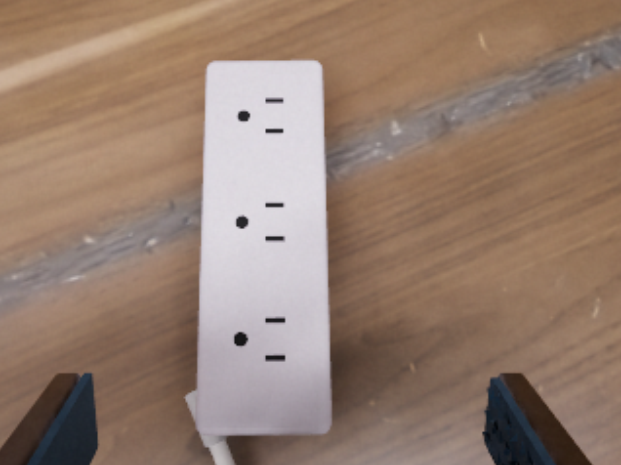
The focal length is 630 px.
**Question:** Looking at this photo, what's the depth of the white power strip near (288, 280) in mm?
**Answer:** 227 millimeters

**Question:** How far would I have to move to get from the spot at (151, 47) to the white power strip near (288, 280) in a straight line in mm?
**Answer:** 145 millimeters

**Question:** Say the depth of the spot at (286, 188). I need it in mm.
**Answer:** 235 millimeters

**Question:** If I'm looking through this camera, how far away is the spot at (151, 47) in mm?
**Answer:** 298 millimeters

